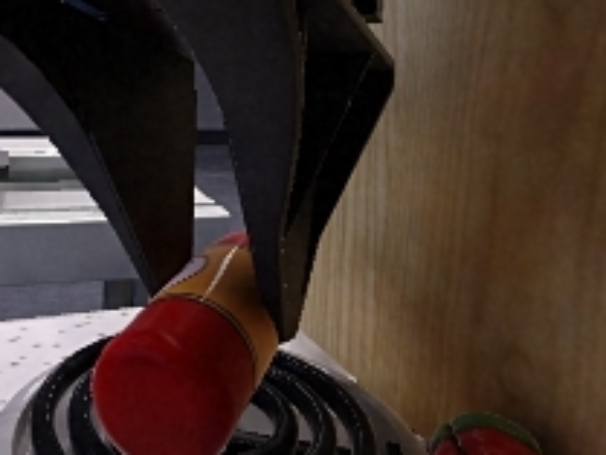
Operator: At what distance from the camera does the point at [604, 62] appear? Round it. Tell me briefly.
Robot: Approximately 17 cm.
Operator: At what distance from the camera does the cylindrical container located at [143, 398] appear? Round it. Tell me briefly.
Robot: Approximately 14 cm.
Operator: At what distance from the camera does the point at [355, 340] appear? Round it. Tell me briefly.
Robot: Approximately 27 cm.
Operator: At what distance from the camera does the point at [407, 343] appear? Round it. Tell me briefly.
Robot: Approximately 24 cm.
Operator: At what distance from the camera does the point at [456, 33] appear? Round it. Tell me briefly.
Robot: Approximately 21 cm.
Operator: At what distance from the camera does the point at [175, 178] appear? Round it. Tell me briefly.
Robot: Approximately 18 cm.
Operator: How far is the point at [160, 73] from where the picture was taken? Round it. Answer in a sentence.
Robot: I'd say 17 cm.
